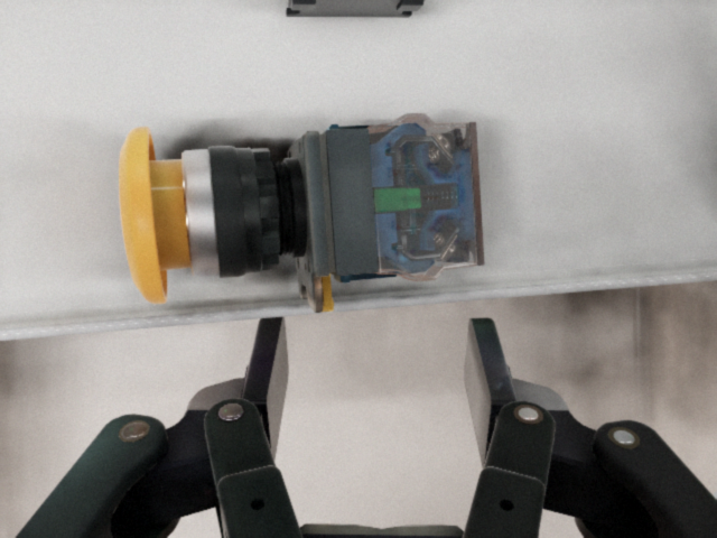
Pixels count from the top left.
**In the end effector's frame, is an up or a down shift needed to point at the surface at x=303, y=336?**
Down.

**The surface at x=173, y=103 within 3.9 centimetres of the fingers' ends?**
No.

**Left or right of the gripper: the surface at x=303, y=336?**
Left.

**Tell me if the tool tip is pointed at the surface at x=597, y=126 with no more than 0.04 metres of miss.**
No.

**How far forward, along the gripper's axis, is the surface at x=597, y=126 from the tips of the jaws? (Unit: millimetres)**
About 25 millimetres.

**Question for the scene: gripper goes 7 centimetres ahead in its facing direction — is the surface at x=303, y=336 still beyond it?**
No.

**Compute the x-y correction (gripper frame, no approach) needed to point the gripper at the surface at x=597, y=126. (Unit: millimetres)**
Right 63 millimetres; up 54 millimetres.

